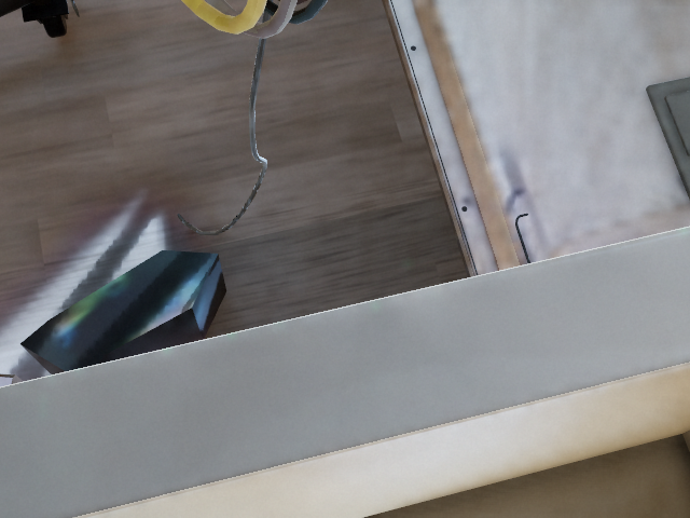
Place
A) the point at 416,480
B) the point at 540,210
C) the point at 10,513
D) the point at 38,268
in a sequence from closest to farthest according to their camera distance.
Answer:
the point at 10,513, the point at 416,480, the point at 540,210, the point at 38,268

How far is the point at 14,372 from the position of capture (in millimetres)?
943

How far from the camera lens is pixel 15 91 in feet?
3.496

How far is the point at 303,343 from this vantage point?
11.7 cm

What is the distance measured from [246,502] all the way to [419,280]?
34.43 inches

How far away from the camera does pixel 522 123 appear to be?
2.442 ft

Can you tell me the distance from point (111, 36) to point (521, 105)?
0.572 meters

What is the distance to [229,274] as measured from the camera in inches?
39.13

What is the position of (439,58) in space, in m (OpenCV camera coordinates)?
(0.081, -0.172, 0.781)

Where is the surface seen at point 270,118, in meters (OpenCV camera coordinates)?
(-0.088, -0.166, 1.068)

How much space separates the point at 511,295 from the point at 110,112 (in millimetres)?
1002

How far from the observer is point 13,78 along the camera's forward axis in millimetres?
1072

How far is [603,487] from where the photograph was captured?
21.5cm

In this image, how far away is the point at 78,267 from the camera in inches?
38.94

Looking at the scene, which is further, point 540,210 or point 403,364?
point 540,210

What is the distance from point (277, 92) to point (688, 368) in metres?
0.991

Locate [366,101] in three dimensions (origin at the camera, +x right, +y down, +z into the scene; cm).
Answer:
(2.5, -18.7, 108.2)

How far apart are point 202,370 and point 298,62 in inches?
39.99

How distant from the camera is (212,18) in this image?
1.148 feet

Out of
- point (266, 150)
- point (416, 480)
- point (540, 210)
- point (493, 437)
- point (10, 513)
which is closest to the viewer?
point (10, 513)

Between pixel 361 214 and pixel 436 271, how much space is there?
106mm

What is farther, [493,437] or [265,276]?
[265,276]

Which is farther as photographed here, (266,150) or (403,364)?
(266,150)
